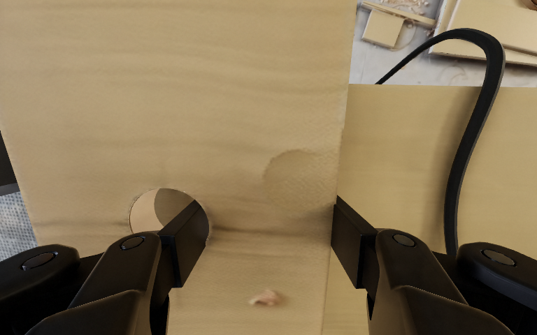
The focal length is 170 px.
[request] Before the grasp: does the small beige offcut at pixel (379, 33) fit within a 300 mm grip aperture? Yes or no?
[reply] Yes.
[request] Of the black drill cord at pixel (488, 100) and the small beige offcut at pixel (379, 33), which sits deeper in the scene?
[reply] The small beige offcut.
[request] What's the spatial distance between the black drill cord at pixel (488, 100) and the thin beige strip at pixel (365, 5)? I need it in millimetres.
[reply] About 1006 mm.
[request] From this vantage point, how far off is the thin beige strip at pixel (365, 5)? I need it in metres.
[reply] About 0.759 m.
